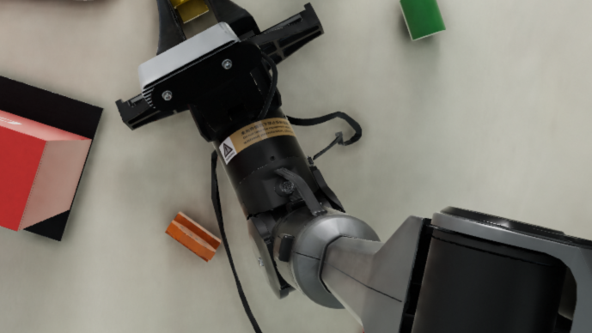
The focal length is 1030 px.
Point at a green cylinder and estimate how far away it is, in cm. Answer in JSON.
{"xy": [424, 7], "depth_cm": 78.9}
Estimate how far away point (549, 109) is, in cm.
80.9
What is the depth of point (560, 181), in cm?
80.6
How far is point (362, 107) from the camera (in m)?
0.814
